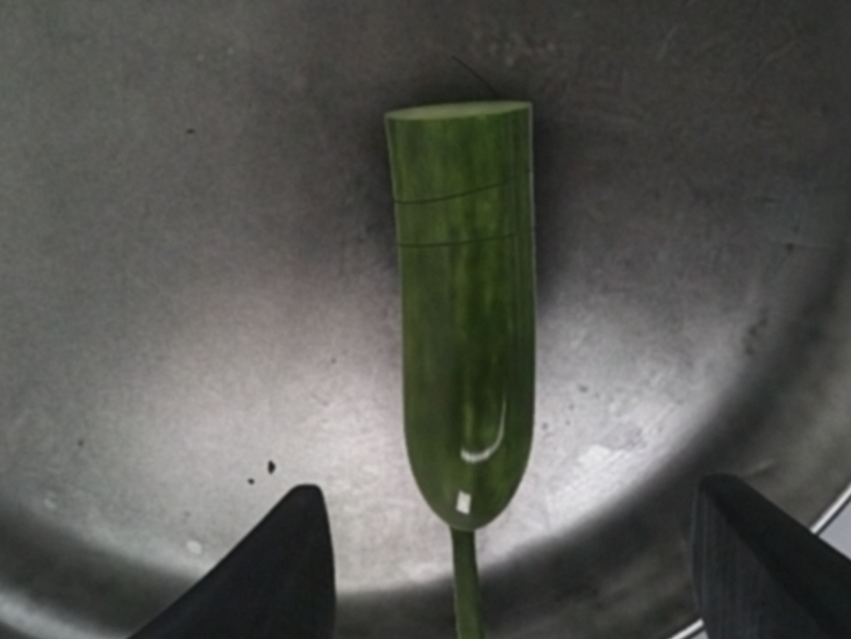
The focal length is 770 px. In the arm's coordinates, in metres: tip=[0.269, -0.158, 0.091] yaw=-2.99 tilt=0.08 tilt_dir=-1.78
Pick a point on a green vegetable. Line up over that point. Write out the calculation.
Green vegetable: pixel (474, 483)
Where the gripper would land: (501, 467)
Offset right in the picture ≈ -0.005 m
Offset up in the picture ≈ -0.002 m
Picture right, in the arm's axes = (cos(yaw), sin(yaw)) = (cos(-2.99), sin(-2.99)) = (-0.989, -0.151)
Picture up, in the arm's axes = (-sin(yaw), cos(yaw)) = (0.151, -0.989)
Move = offset right × picture right + offset up × picture up = -0.005 × (-0.989, -0.151) + (-0.002) × (0.151, -0.989) = (0.005, 0.003) m
Goal = tip + move = (0.269, -0.158) + (0.005, 0.003) = (0.274, -0.155) m
Distance to move = √(0.005² + 0.003²) = 0.006 m
Lined up already (within 0.02 m)? 0.006 < 0.02, so yes
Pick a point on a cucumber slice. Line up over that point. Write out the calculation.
Cucumber slice: pixel (490, 132)
Where the gripper would land: (501, 467)
Offset right in the picture ≈ -0.001 m
Offset up in the picture ≈ 0.060 m
Picture right, in the arm's axes = (cos(yaw), sin(yaw)) = (cos(-2.99), sin(-2.99)) = (-0.989, -0.151)
Picture up, in the arm's axes = (-sin(yaw), cos(yaw)) = (0.151, -0.989)
Move = offset right × picture right + offset up × picture up = -0.001 × (-0.989, -0.151) + 0.060 × (0.151, -0.989) = (0.010, -0.059) m
Goal = tip + move = (0.269, -0.158) + (0.010, -0.059) = (0.279, -0.217) m
Distance to move = √(0.010² + (-0.059)²) = 0.060 m
Lined up already (within 0.02 m)? 0.060 ≥ 0.02, so no
